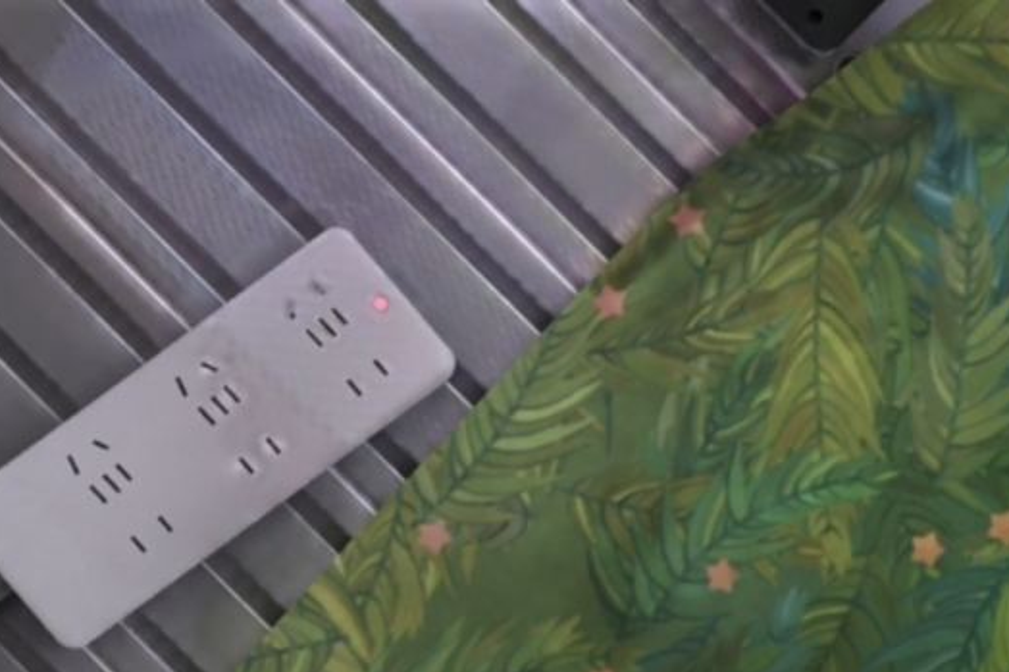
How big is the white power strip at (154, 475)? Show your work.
Physical span ≈ 19.1 cm
Opposite edges: (7, 583), (402, 294)
Span in the image = √((402 - 7)² + (583 - 294)²) = 489 px
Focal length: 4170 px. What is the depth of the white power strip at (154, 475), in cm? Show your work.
Depth = focal length × physical span / span in the image = 4170 × 19.1 / 489 = 162.9 cm
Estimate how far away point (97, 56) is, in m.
1.667
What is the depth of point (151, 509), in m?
1.626
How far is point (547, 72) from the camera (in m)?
1.671
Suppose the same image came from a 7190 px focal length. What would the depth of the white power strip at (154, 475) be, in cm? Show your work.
Depth = focal length × physical span / span in the image = 7190 × 19.1 / 489 = 280.8 cm
